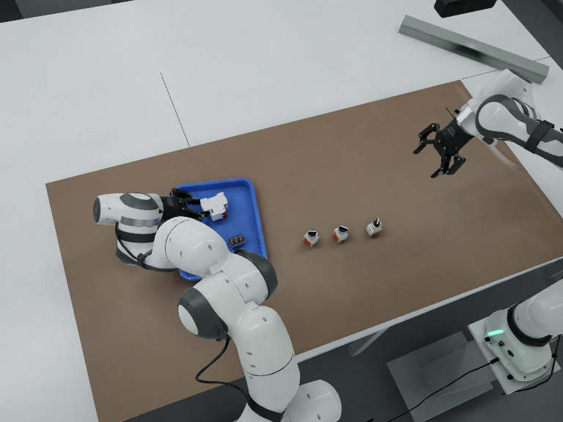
Which of the two, the point at [487, 11] or the point at [104, 42], is further from the camera? -> The point at [487, 11], it's more distant.
Is the point at [211, 12] further back in the scene than the point at [376, 210]? Yes or no? -> Yes
What's the camera's distance to the point at [459, 317]? -> The depth is 2.21 m.
Compute the depth of the point at [49, 369] in camera coordinates. -> 1.25 m, roughly.
How far does the point at [28, 23] lie from the point of view of this shot? -> Maybe 1.84 m.
